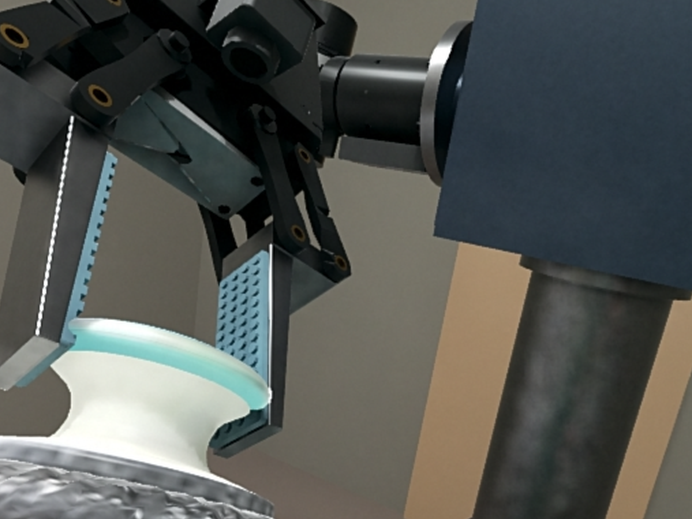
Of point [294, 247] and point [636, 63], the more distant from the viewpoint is point [636, 63].
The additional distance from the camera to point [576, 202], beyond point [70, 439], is 0.397 metres.
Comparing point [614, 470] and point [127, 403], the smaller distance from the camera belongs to point [127, 403].
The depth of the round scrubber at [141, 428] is 0.122 metres.
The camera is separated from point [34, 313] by 0.120 metres.
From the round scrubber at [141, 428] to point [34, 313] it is 0.030 metres.
